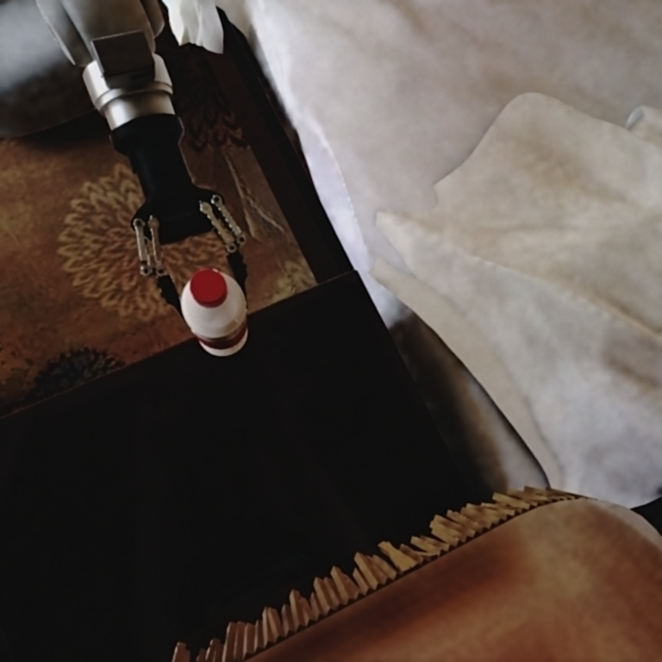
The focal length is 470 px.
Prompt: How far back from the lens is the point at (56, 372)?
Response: 1142 mm

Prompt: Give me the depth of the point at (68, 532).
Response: 563 mm

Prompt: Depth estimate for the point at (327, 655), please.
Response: 167 mm

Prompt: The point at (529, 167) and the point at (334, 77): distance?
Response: 368 mm

